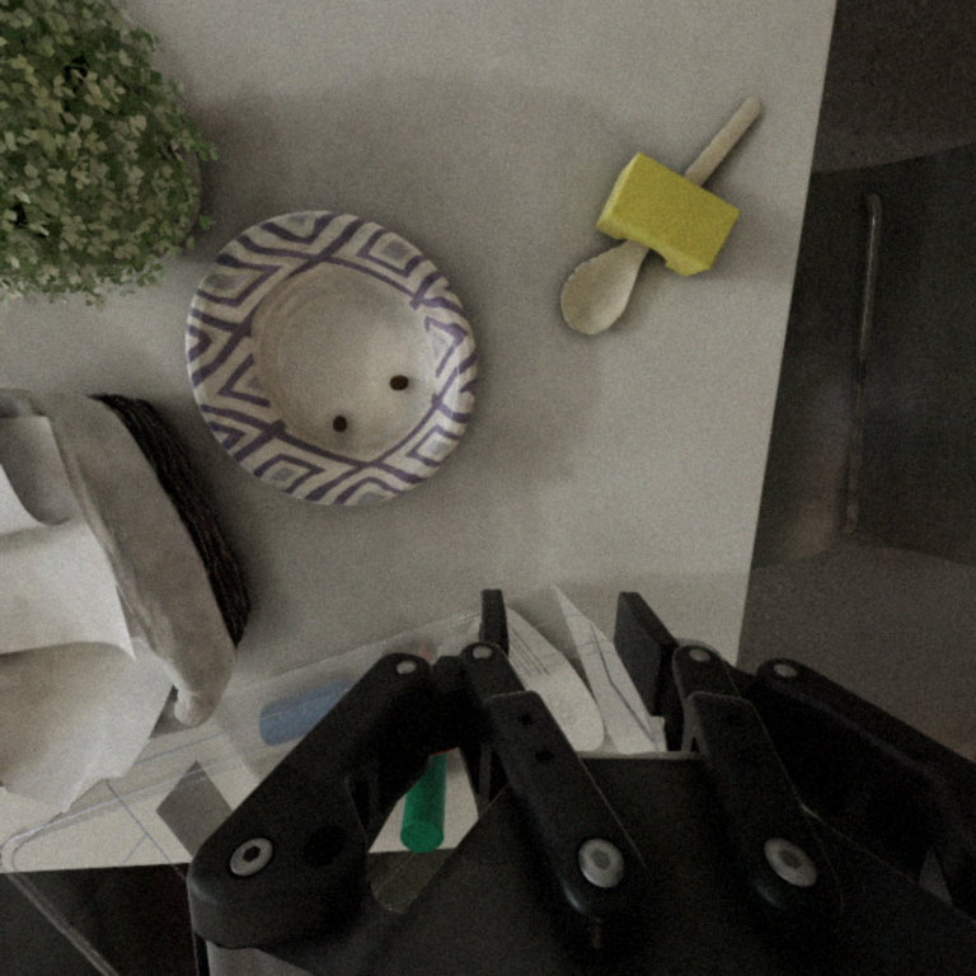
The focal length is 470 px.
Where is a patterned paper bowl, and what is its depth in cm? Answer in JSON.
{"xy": [333, 323], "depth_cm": 27.1}
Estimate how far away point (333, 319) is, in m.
0.270
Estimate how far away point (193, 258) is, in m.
0.260
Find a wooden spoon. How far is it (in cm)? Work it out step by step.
Pixel: (614, 277)
Edge pixels: (573, 272), (630, 295)
Apparent size = √((630 − 573)² + (295 − 272)²) = 61 px
Actual size ≈ 3.5 cm
Depth = focal length × actual size / apparent size = 470 × 3.5 / 61 = 27.0 cm
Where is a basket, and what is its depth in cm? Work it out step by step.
Pixel: (142, 530)
Edge pixels: (75, 391), (218, 702)
Apparent size = √((218 − 75)² + (702 − 391)²) = 342 px
Actual size ≈ 17.0 cm
Depth = focal length × actual size / apparent size = 470 × 17.0 / 342 = 23.4 cm
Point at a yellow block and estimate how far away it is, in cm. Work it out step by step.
Pixel: (637, 198)
Edge pixels: (613, 188), (721, 246)
Apparent size = √((721 − 613)² + (246 − 188)²) = 123 px
Actual size ≈ 6.3 cm
Depth = focal length × actual size / apparent size = 470 × 6.3 / 123 = 24.1 cm
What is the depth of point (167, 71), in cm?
23.5
